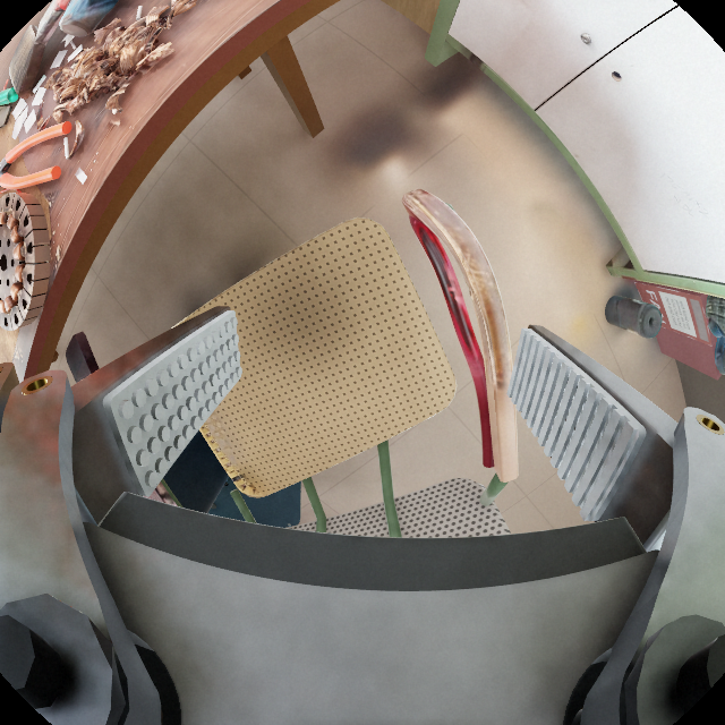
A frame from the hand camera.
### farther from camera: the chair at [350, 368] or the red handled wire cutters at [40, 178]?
the chair

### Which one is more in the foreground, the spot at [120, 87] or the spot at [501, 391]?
the spot at [120, 87]

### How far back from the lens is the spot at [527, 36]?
around 37 cm

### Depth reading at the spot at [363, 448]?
around 55 cm

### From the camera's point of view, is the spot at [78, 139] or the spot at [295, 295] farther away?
the spot at [295, 295]

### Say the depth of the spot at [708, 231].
around 36 cm

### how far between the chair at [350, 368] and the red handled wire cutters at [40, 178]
around 46 cm

